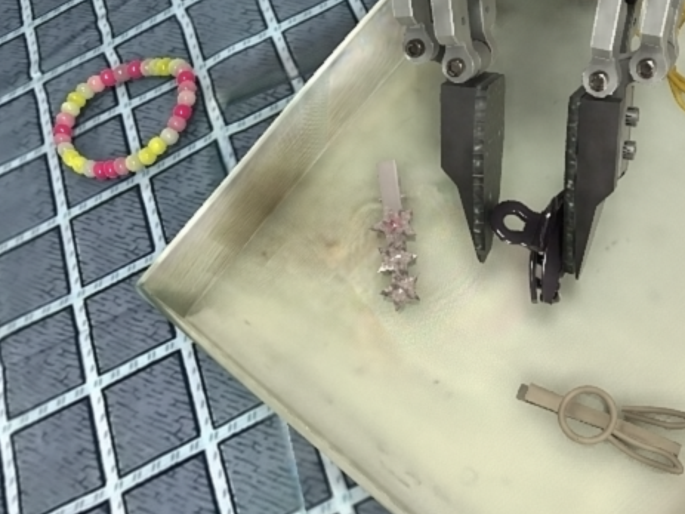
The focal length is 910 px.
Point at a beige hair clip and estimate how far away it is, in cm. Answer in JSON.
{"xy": [565, 405], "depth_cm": 28.9}
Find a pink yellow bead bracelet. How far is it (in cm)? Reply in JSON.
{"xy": [181, 111], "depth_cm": 39.2}
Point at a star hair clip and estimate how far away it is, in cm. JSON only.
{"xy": [394, 258], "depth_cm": 33.0}
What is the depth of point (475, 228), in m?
0.278
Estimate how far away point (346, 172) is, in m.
0.363
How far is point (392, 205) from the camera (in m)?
0.341
